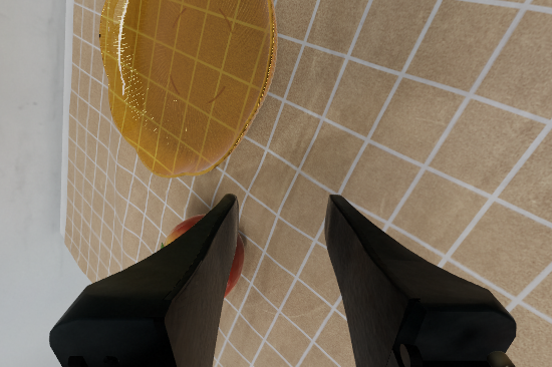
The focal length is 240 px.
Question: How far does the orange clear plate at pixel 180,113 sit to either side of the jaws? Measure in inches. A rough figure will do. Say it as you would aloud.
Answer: Left by five inches.

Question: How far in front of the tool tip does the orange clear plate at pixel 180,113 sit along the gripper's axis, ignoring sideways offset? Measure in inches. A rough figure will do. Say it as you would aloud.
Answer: Seven inches.

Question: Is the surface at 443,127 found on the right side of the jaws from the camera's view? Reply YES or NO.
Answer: YES.

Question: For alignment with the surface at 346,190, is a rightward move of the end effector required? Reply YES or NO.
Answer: YES.

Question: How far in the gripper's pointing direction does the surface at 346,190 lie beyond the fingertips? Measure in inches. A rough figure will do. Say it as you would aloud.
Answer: Two inches.

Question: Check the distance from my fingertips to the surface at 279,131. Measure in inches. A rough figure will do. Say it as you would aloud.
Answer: Four inches.

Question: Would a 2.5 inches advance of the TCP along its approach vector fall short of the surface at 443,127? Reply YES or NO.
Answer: NO.

